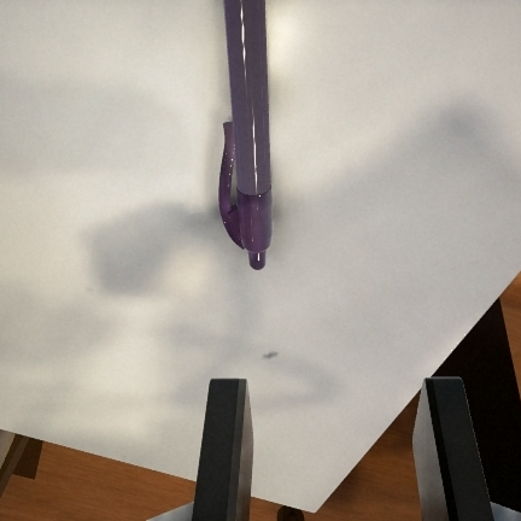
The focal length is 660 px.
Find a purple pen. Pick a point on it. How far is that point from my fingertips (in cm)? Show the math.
Where the fingertips would meet: pixel (334, 403), depth ≈ 12.7 cm
Purple pen: pixel (247, 212), depth ≈ 19.9 cm
Forward = object depth − fingertip depth = 19.9 − 12.7 = 7.2 cm
Right of the fingertips ≈ -2.3 cm
Down from the fingertips ≈ -4.2 cm
Straight-line distance = √(forward² + right² + down²) = √(7.2² + (-2.3)² + (-4.2)²) = 8.6 cm
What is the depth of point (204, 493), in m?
0.102
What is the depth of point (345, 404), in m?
0.276
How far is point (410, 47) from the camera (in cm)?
17.4
